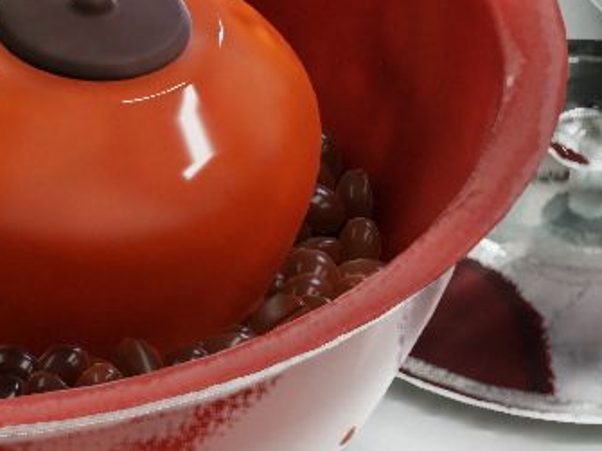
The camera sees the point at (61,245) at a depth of 0.473m.
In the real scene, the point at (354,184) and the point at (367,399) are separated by 0.056m, point to point.
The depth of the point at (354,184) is 0.524m.
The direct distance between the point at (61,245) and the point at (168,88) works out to 0.025m.
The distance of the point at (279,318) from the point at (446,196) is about 0.030m.
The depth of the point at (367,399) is 0.476m.
